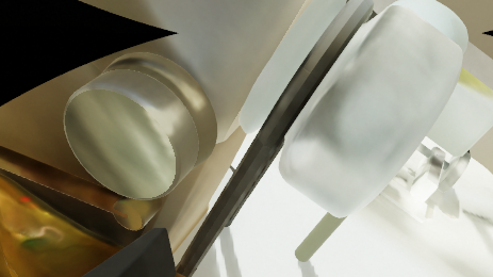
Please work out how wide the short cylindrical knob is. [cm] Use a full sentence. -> The short cylindrical knob is roughly 5.7 cm across.
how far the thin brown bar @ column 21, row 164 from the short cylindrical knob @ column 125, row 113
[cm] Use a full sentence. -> The distance separating the thin brown bar @ column 21, row 164 and the short cylindrical knob @ column 125, row 113 is roughly 8.5 cm.
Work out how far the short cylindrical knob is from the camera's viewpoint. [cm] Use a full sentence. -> Seen from the camera, the short cylindrical knob lies at a depth of 20.3 cm.
